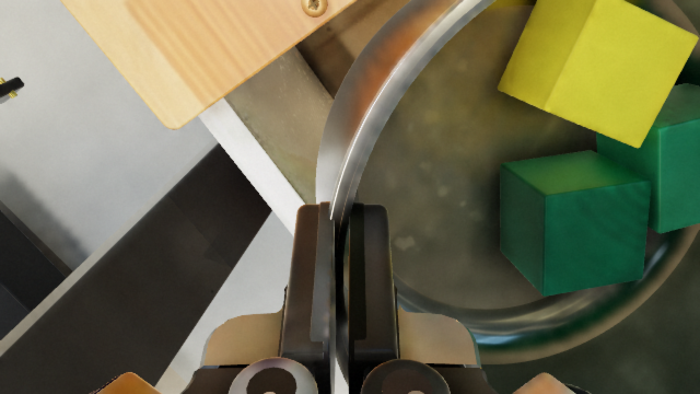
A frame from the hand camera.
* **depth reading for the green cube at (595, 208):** 6 inches
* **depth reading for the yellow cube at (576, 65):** 5 inches
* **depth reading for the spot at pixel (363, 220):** 4 inches
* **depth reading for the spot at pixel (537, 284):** 6 inches
